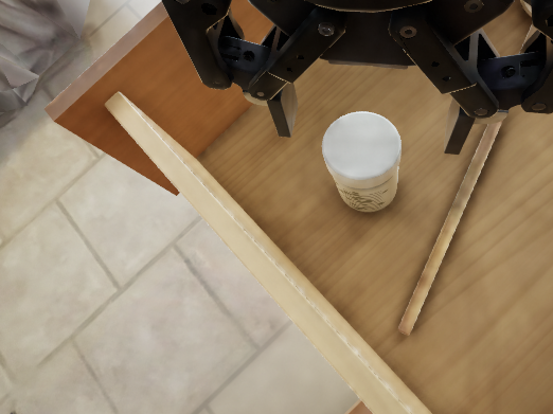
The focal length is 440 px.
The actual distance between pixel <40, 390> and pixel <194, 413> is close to 0.360 m.
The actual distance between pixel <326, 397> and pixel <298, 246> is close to 0.662 m.
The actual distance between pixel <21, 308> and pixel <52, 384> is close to 0.193 m.
